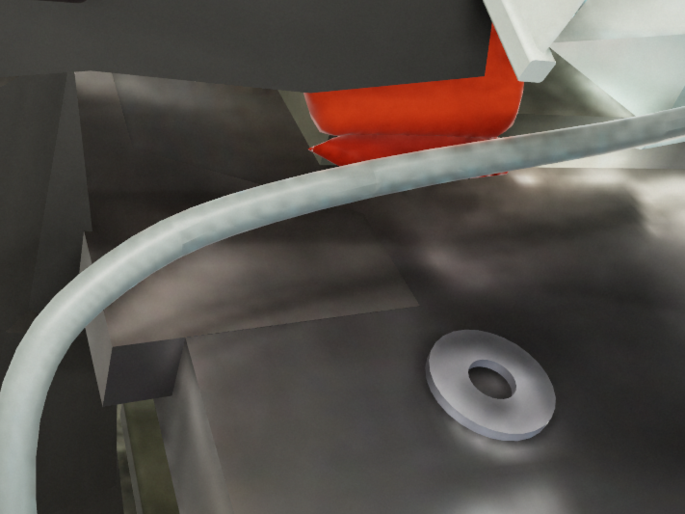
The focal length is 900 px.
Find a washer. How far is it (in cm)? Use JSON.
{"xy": [533, 404], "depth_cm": 14.1}
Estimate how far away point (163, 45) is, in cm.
13.6
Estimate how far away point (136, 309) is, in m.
0.141
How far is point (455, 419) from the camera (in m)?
0.138
